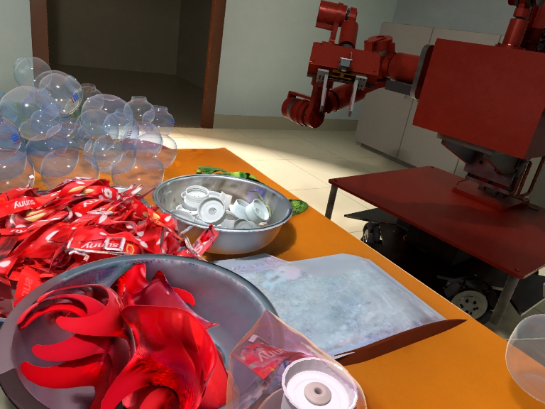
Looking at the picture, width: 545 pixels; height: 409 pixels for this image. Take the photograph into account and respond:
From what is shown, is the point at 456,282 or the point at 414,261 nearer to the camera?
the point at 456,282

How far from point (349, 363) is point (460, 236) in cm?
60.1

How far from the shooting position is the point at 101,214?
56.4 cm

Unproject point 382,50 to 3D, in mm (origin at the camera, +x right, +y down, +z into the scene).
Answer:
(331, -463, 1264)

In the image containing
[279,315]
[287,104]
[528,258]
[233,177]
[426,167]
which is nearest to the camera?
[279,315]

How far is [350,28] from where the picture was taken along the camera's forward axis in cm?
103.9

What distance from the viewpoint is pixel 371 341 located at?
546 millimetres

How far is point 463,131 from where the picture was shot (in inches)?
41.54

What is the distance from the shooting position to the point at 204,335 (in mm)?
356

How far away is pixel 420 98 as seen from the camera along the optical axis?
113.5 cm

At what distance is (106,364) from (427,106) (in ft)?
3.319

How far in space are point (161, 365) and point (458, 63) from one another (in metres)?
0.996

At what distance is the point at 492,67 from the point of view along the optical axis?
984 mm

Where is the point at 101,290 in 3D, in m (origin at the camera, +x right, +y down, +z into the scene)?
(-0.184, 0.092, 0.453)

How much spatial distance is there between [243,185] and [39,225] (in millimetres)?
407

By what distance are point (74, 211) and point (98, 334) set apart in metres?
0.293

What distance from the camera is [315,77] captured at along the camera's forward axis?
1007 mm

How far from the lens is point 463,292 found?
105.2 cm

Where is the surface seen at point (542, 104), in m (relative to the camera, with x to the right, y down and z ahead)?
(0.586, -0.216, 0.914)

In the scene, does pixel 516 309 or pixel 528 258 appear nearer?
pixel 528 258

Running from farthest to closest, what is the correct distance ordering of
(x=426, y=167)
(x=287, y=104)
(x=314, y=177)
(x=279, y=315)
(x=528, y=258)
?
(x=314, y=177)
(x=426, y=167)
(x=287, y=104)
(x=528, y=258)
(x=279, y=315)

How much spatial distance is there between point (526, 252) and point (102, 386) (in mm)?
942

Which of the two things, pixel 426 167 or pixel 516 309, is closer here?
pixel 516 309
